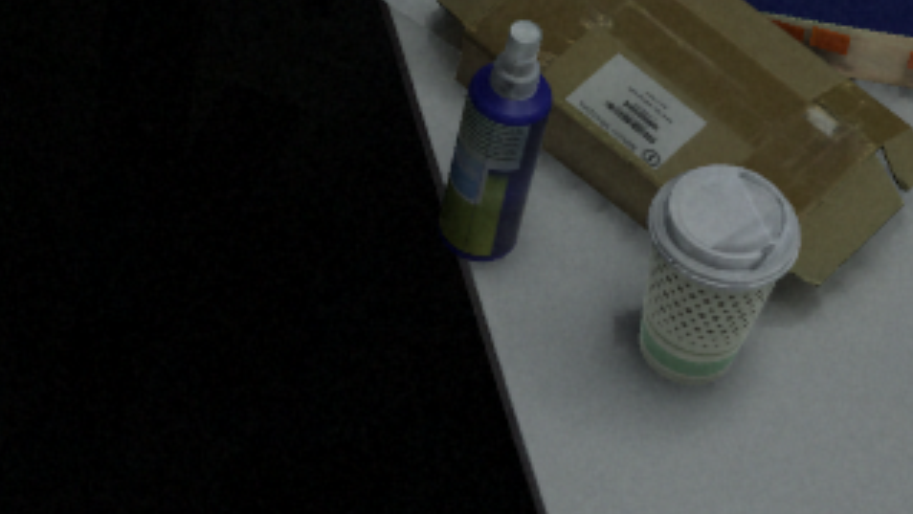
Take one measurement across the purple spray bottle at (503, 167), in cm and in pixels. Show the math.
Actual size ≈ 4.9 cm
Edge pixels: (454, 155), (533, 175)
Size in pixels = sqrt((533 - 454)^2 + (175 - 155)^2) = 81 px
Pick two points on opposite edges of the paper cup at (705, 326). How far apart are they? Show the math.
Actual size ≈ 6.4 cm
Edge pixels: (643, 307), (745, 338)
Size in pixels = sqrt((745 - 643)^2 + (338 - 307)^2) = 107 px
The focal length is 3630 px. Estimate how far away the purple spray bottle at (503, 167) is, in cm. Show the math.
Depth = focal length * actual size / size in pixels = 3630 * 4.9 / 81 = 219.6 cm
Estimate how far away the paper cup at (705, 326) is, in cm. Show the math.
Depth = focal length * actual size / size in pixels = 3630 * 6.4 / 107 = 217.1 cm
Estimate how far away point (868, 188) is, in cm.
227.4
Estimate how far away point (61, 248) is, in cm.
311.8
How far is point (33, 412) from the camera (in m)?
2.901
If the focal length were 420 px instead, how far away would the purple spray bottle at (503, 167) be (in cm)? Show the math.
Depth = focal length * actual size / size in pixels = 420 * 4.9 / 81 = 25.4 cm
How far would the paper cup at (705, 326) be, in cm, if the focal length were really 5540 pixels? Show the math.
Depth = focal length * actual size / size in pixels = 5540 * 6.4 / 107 = 331.4 cm
